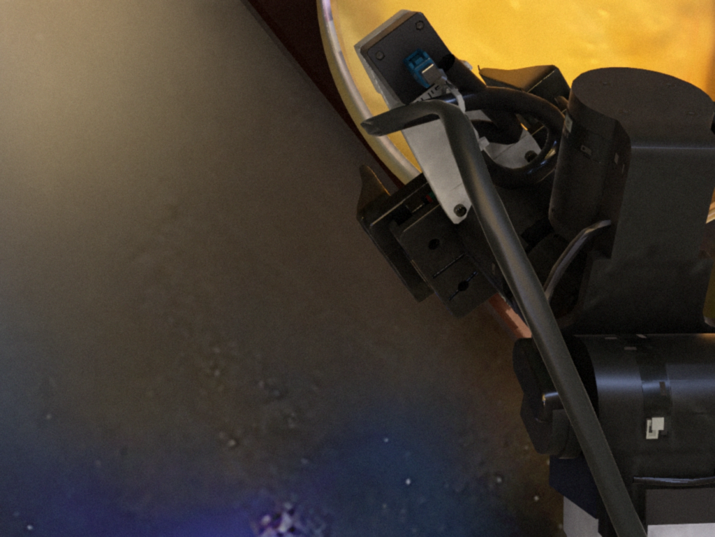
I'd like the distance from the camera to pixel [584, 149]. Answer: 61.8cm.
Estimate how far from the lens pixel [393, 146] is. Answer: 85.9cm.
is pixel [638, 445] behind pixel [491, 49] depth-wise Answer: No.
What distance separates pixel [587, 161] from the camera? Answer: 61.8cm.
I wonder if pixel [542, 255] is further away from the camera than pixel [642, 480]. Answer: Yes.
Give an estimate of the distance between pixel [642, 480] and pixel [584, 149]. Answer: 12.9cm.
